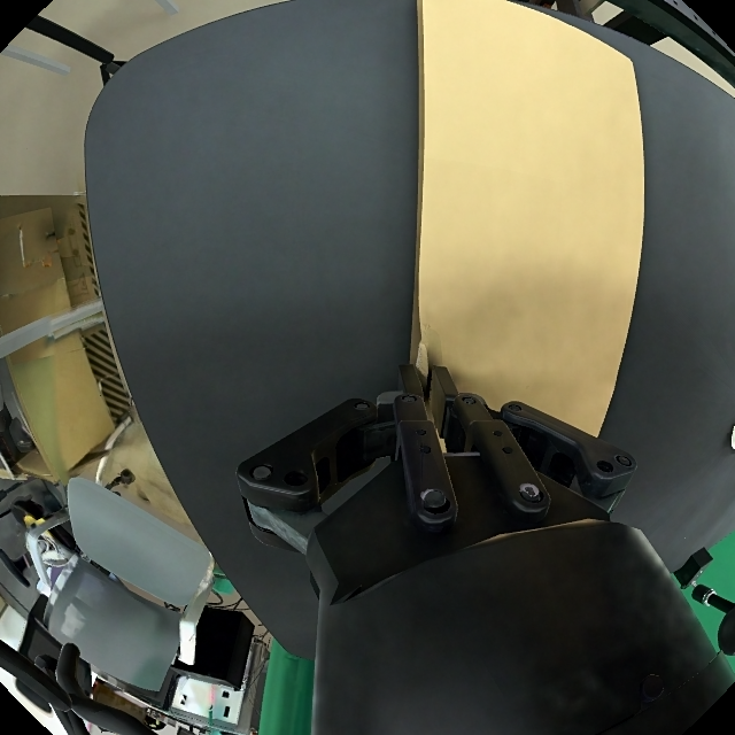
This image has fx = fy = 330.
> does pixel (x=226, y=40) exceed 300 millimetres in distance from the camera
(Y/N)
N
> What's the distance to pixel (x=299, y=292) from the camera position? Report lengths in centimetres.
Maybe 17 centimetres.
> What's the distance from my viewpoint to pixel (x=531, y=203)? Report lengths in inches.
Estimated at 5 inches.
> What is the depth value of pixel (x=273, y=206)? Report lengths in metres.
Maybe 0.15 metres.
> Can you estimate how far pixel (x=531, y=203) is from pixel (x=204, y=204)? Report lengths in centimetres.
They're about 17 centimetres apart.
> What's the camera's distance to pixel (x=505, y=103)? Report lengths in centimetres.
Estimated at 12 centimetres.
